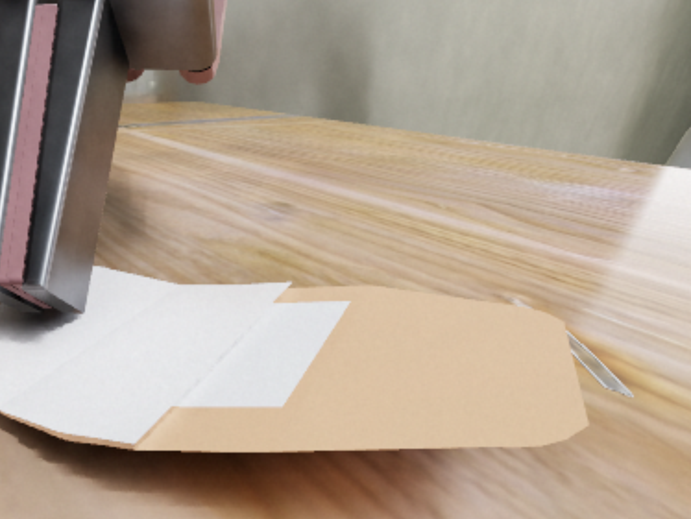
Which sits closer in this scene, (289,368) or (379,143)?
(289,368)

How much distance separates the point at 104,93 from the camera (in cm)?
8.8

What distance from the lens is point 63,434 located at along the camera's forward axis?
1.95 inches

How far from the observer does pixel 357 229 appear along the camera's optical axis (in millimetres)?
164

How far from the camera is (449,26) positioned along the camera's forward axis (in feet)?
3.393

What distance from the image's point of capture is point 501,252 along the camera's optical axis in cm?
15.7

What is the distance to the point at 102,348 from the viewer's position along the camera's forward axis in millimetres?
71

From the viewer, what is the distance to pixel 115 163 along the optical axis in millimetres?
233

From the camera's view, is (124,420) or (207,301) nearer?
(124,420)

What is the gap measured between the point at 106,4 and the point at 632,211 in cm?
20.9

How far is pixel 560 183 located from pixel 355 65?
2.232 feet

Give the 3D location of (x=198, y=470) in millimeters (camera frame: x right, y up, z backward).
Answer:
(-21, -29, -55)

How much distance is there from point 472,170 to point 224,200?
15.2cm

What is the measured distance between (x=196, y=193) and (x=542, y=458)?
6.41 inches

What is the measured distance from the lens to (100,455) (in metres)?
0.054

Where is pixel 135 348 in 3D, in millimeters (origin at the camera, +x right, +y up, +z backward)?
(-37, -16, -69)

